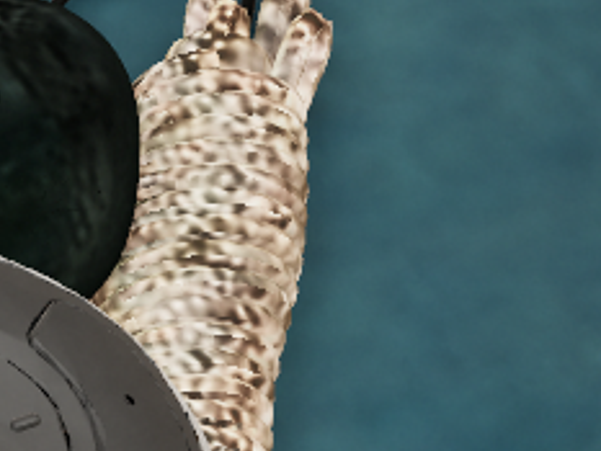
<question>What's the straight distance from the spot at (119, 1) over to the spot at (475, 19) in centimeters?</question>
<answer>8.6</answer>
<question>What's the straight distance from the spot at (437, 3) over to the spot at (99, 374) in centimeters?</question>
<answer>53.4</answer>
<question>What's the straight distance from the spot at (535, 441) over to the spot at (145, 19) in centimeters?</question>
<answer>14.7</answer>
<question>Estimate the distance between the camera and the spot at (475, 19). [centimeters]</question>
<answer>116.5</answer>
<question>Find which of the spot at (535, 441) and the spot at (70, 336) lies farther from the camera.</question>
<answer>spot at (535, 441)</answer>
